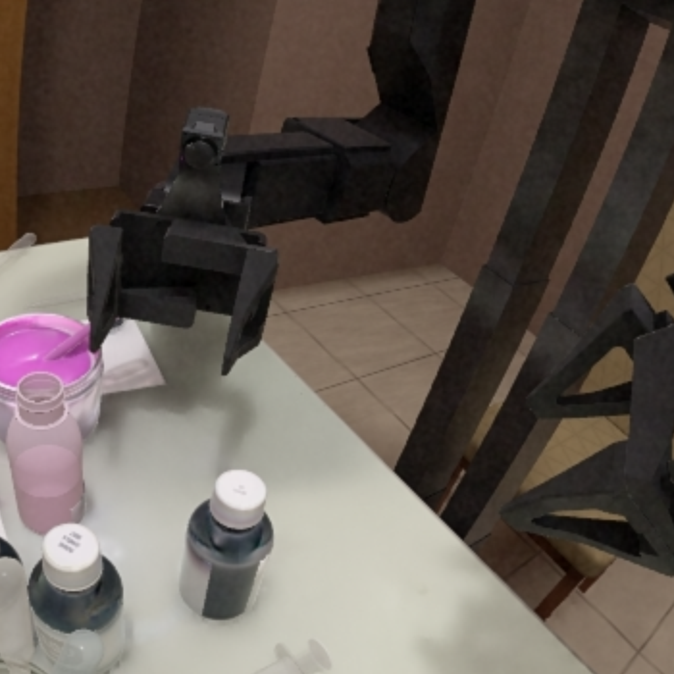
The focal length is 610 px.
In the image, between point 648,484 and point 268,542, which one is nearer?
point 648,484

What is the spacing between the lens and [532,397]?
285 millimetres

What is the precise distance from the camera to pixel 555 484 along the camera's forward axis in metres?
0.215

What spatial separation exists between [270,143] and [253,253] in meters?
0.205

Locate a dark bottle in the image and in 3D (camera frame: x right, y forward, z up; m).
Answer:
(207, 565), at (-0.068, 0.303, -0.120)

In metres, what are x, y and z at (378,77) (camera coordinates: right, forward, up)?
(0.048, 0.643, 0.288)

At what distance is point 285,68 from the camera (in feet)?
5.948

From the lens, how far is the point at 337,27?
6.015ft

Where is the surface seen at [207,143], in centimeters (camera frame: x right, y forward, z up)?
(-7.5, 34.0, 11.3)

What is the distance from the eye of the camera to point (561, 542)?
3.463 feet

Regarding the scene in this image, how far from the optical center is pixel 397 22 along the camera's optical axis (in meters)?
0.548

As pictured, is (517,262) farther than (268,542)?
Yes

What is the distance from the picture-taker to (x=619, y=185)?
19.94 inches

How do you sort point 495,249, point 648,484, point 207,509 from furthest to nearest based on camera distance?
1. point 495,249
2. point 207,509
3. point 648,484

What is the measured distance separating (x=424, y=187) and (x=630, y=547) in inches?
21.55

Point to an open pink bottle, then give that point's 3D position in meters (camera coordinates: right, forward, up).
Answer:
(47, 507), at (-0.174, 0.331, -0.102)

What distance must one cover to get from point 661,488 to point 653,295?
1.279m

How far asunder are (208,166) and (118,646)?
0.920 ft

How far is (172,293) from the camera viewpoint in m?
0.393
